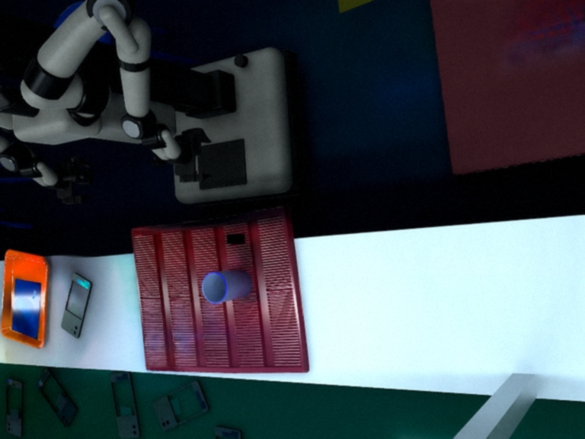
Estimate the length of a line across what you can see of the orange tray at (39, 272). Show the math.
True span ≈ 25.5 cm
Endpoints: (22, 342), (27, 253)
Apparent span = √((27 − 22)² + (342 − 253)²) = 89 px
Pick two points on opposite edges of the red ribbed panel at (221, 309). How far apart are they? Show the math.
True span ≈ 34.1 cm
Endpoints: (211, 218), (228, 373)
Apparent span = √((228 − 211)² + (373 − 218)²) = 156 px
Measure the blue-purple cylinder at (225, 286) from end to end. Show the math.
True span ≈ 10.5 cm
Endpoints: (202, 289), (251, 283)
Apparent span = √((251 − 202)² + (289 − 283)²) = 49 px
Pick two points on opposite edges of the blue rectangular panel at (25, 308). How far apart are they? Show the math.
True span ≈ 15.5 cm
Endpoints: (24, 334), (28, 280)
Apparent span = √((28 − 24)² + (334 − 280)²) = 54 px
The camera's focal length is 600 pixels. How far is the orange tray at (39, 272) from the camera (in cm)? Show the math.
Depth = focal length × true span / apparent span = 600 × 25.5 / 89 = 171.9 cm
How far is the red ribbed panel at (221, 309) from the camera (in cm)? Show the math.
Depth = focal length × true span / apparent span = 600 × 34.1 / 156 = 131.2 cm
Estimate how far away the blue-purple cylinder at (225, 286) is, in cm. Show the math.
Depth = focal length × true span / apparent span = 600 × 10.5 / 49 = 128.6 cm
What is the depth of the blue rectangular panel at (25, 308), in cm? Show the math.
Depth = focal length × true span / apparent span = 600 × 15.5 / 54 = 172.2 cm
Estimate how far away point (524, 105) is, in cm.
166.5
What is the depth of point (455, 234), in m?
1.058
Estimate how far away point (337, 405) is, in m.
1.190
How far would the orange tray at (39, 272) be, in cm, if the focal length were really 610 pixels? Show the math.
Depth = focal length × true span / apparent span = 610 × 25.5 / 89 = 174.8 cm
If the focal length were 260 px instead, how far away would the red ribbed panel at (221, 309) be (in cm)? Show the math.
Depth = focal length × true span / apparent span = 260 × 34.1 / 156 = 56.8 cm
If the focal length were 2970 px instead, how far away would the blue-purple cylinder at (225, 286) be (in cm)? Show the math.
Depth = focal length × true span / apparent span = 2970 × 10.5 / 49 = 636.4 cm
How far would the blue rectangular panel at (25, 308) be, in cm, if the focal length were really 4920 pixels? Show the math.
Depth = focal length × true span / apparent span = 4920 × 15.5 / 54 = 1412.2 cm
